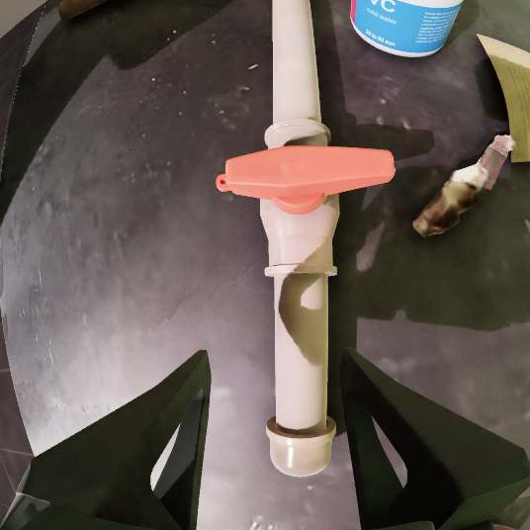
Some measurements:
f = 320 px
In the approach direction, what's the distance between the fingertips and the crumpled brown scrap at pixel (x=471, y=179) (m)? Ignoring sideways offset, the crumpled brown scrap at pixel (x=471, y=179) is ahead of the fingertips along the gripper's pointing direction by 0.059 m.
How close are the fingertips to the white glue bottle at pixel (x=420, y=14), distance-wise (m)? From the end effector fingertips to the white glue bottle at pixel (x=420, y=14) it is 0.205 m.
The surface at (x=521, y=341): how far in front of the fingers, along the direction the hand points (m)? Depth-wise, along the approach, the surface at (x=521, y=341) lies in front of the fingers by 0.031 m.
Do I correct left or right to get aligned with the surface at (x=521, y=341)? Compared with the jaws, the surface at (x=521, y=341) is off to the right.
The surface at (x=88, y=14): nearer than 0.3 m to the end effector's fingertips? (yes/no) No
Are my fingertips within 0.2 m of the surface at (x=239, y=331)? (yes/no) Yes
lateral offset of the crumpled brown scrap at pixel (x=471, y=179) from the gripper fingers (m)? Centering the tool tip on the crumpled brown scrap at pixel (x=471, y=179) calls for a sideways translation of 0.103 m to the right.
Tell me whether the hand should shift up or down, as the wrist camera sees it, to point at the crumpled brown scrap at pixel (x=471, y=179). To be aimed dead at the crumpled brown scrap at pixel (x=471, y=179), I should move in my camera view up.
